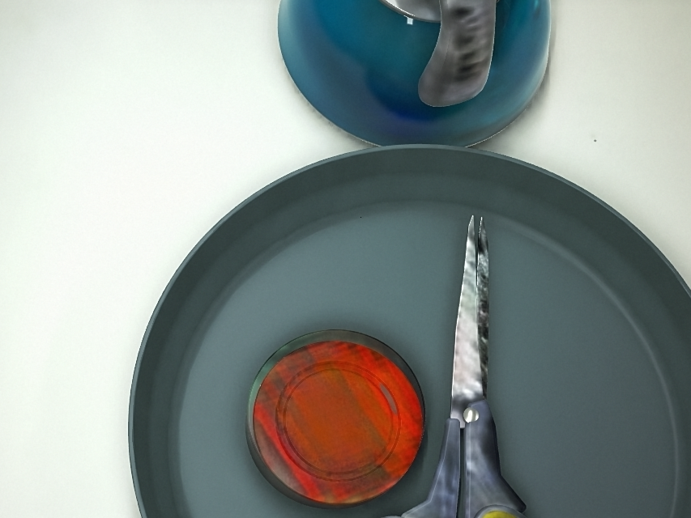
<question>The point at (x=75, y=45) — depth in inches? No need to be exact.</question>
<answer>I'd estimate 28 in.</answer>
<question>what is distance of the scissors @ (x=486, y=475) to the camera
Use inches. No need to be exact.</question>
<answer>About 25 in from the camera.</answer>
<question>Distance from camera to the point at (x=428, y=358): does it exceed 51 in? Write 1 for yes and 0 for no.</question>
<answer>0</answer>
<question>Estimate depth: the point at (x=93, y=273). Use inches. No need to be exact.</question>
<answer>The depth is 27 in.</answer>
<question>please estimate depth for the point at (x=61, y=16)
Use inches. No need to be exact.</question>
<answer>That's 29 in.</answer>
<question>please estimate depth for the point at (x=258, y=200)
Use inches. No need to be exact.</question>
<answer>26 in, roughly.</answer>
